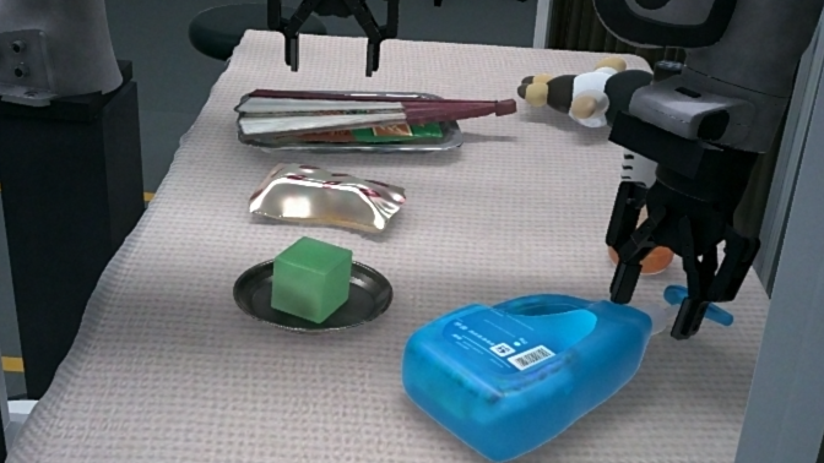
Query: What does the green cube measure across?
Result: approx. 7.3 cm
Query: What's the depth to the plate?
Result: approx. 105.0 cm
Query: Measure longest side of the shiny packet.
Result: approx. 14.6 cm
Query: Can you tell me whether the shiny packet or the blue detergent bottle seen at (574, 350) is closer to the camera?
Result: the blue detergent bottle
